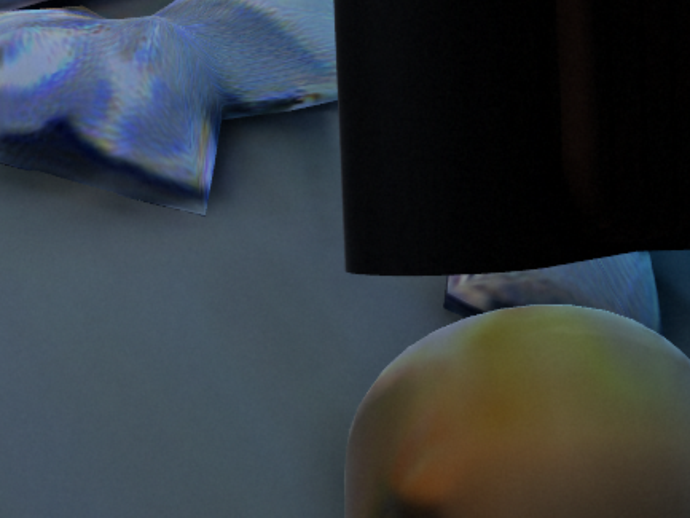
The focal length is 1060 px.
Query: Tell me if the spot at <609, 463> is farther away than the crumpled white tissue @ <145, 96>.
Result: No
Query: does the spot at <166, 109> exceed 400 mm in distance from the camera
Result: No
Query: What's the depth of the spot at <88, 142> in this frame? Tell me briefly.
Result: 281 mm from the camera.
